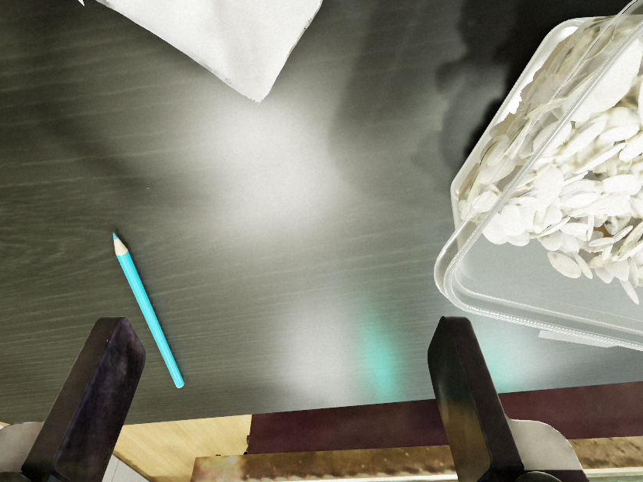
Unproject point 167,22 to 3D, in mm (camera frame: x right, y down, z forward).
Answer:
(-62, -88, 154)

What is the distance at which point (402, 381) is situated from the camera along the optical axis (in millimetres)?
343

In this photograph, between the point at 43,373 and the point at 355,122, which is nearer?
the point at 355,122

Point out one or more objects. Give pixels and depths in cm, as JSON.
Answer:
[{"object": "blue rod", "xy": [168, 360], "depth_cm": 30.2}]

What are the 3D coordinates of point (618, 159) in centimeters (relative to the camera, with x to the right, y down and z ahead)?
(13.4, -3.7, 17.5)

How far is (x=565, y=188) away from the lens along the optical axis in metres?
0.182

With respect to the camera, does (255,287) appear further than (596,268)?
Yes

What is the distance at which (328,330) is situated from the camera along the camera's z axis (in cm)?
29.2

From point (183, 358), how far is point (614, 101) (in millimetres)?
321

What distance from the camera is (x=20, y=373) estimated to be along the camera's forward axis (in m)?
0.323

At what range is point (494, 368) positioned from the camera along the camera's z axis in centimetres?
33.1

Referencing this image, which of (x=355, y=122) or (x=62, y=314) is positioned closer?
(x=355, y=122)

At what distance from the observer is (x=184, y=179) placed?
0.204 m

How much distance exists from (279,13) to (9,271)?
242 mm

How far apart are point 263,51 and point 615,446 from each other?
46.4cm

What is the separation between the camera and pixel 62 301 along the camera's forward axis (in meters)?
0.264

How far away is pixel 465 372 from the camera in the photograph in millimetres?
86

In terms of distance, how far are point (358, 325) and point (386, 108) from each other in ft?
0.545
